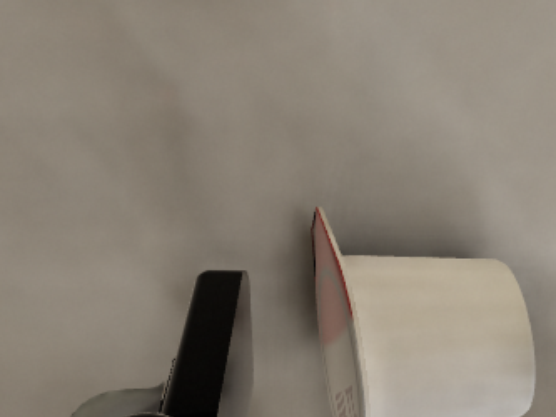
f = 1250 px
[INFO] depth reading for point x=500, y=396: 18.4 cm.
[INFO] range to point x=276, y=45: 18.9 cm.
[INFO] point x=409, y=69 camera range: 18.9 cm.
[INFO] point x=166, y=279 distance to camera: 20.9 cm.
